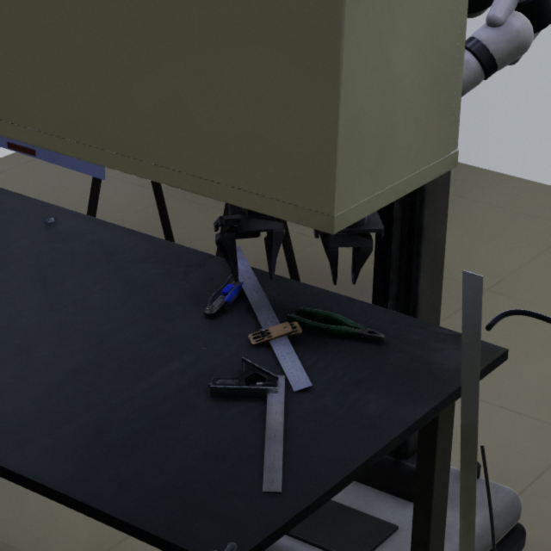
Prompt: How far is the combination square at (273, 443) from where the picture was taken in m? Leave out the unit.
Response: 2.1

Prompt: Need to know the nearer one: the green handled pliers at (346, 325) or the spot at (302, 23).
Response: spot at (302, 23)

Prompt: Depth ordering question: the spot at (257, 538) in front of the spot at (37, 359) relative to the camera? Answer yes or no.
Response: yes

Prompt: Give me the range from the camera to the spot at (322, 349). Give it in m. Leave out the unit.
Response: 2.4

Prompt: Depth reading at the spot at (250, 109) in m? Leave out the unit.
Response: 1.6

